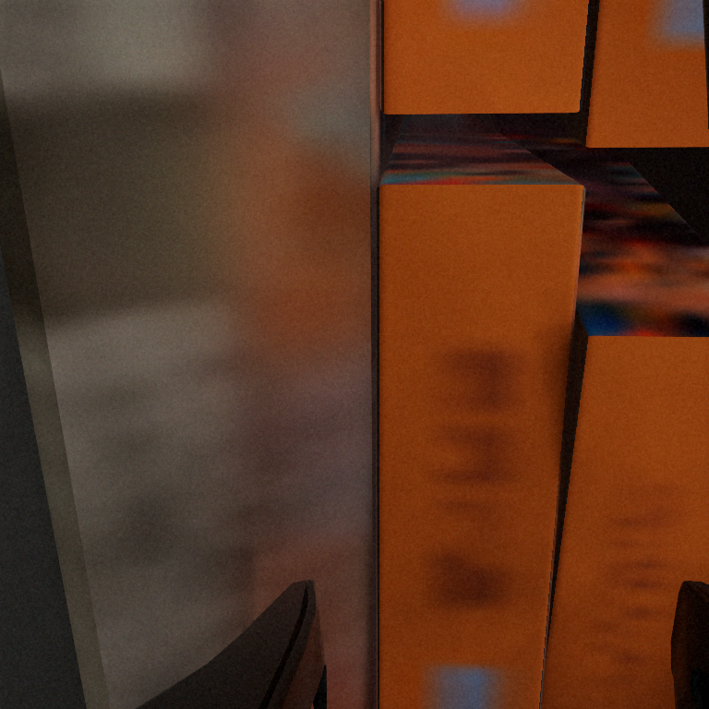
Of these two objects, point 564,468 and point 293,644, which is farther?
point 564,468

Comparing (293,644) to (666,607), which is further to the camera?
(666,607)

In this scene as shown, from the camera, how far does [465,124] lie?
253 mm

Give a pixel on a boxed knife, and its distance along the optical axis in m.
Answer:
(466,630), 0.128 m

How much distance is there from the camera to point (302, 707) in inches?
3.03

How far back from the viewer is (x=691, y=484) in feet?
0.377

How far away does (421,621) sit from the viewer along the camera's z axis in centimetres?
12.8

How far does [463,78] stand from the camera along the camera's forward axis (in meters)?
0.112

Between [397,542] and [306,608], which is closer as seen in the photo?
[306,608]

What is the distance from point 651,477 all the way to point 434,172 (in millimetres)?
58

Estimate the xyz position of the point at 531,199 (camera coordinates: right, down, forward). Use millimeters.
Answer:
(24, -21, 105)

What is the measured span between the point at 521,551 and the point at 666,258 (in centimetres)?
5.6

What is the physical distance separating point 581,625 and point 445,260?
0.069 m

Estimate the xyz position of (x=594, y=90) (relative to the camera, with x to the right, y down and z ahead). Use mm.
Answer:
(35, -39, 111)

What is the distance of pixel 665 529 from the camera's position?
0.119m

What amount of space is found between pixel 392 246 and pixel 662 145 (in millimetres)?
44

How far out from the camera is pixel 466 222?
0.349ft

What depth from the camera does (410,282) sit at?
0.110m
